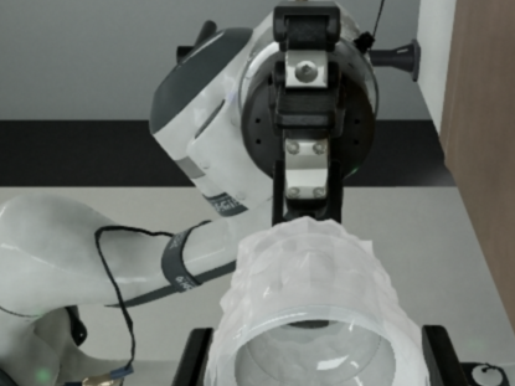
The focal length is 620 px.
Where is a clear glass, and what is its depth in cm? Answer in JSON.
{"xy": [305, 343], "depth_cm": 16.8}
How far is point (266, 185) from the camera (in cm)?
41.7
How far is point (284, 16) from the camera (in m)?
0.248
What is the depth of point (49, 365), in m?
0.663
